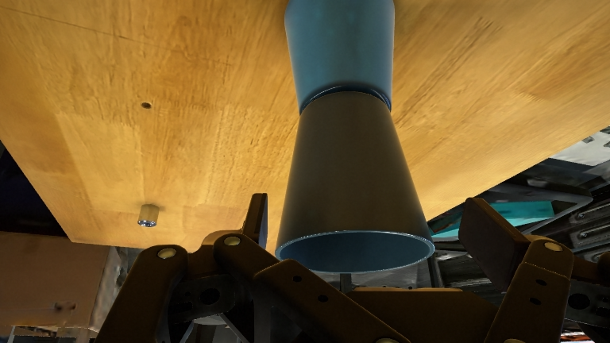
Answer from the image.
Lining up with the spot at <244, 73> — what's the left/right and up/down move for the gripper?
Shift it 75 millimetres left and 42 millimetres up.

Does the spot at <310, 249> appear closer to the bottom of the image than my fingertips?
Yes.

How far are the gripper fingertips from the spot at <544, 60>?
Estimated at 231 millimetres.

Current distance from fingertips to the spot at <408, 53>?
That's about 166 millimetres.

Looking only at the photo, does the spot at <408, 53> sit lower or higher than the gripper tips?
The spot at <408, 53> is higher in the photo.

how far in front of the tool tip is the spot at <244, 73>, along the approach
Roughly 160 millimetres ahead of the tips.

